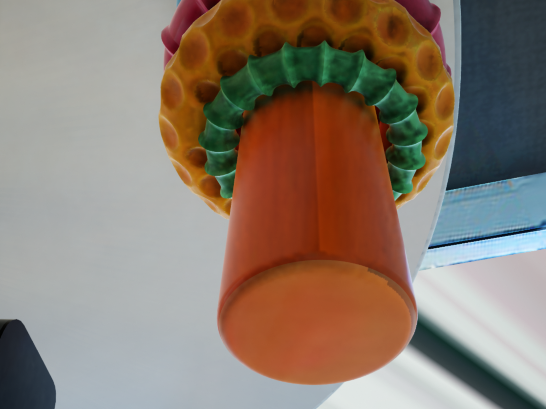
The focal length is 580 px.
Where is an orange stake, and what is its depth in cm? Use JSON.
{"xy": [307, 288], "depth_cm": 10.6}
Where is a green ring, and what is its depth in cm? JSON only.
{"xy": [403, 156], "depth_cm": 16.2}
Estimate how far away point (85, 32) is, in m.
0.277
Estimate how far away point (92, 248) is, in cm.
36.5
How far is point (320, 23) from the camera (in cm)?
14.7
